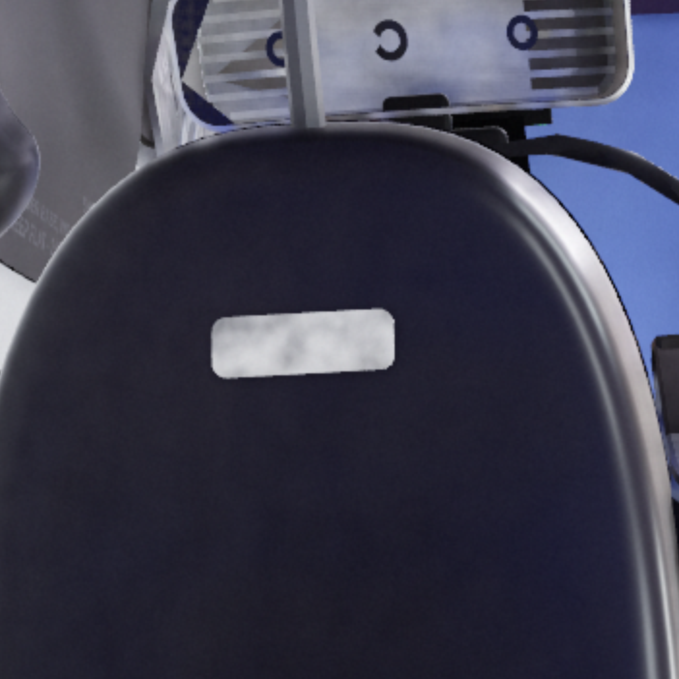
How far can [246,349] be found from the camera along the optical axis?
0.079 meters

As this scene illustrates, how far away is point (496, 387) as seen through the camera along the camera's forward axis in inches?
3.04

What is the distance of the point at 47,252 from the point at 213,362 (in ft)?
1.377

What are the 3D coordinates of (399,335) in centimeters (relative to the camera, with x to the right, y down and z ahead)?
(0.4, 0.0, 7.8)

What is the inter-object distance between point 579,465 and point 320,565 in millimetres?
18

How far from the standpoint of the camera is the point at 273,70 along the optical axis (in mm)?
191

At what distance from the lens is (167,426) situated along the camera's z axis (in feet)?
0.259

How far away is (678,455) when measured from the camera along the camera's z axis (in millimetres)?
114

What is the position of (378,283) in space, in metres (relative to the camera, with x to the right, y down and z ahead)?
(0.003, -0.004, 0.079)

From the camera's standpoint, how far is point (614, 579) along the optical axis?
74 millimetres

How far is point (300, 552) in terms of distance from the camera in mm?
77

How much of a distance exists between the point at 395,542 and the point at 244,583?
0.034 ft

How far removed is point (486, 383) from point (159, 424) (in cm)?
2.2

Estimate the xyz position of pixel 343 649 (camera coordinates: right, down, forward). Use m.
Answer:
(0.000, 0.020, 0.076)

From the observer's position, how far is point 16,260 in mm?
453

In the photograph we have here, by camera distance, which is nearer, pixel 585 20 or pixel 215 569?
pixel 215 569

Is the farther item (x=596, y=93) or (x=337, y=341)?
(x=596, y=93)

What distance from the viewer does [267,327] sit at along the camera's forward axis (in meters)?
0.079

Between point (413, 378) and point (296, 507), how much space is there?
0.012 meters

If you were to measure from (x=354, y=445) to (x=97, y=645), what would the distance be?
0.069ft
